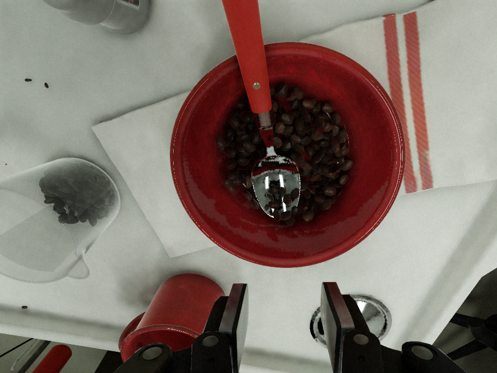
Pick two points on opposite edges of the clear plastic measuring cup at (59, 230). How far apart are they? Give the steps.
True size ≈ 9.8 cm
Edge pixels: (59, 159), (59, 280)
Size in the image = 280 - 159 = 121 px
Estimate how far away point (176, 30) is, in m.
0.221
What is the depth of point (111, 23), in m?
0.196
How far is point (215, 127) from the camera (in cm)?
23.3
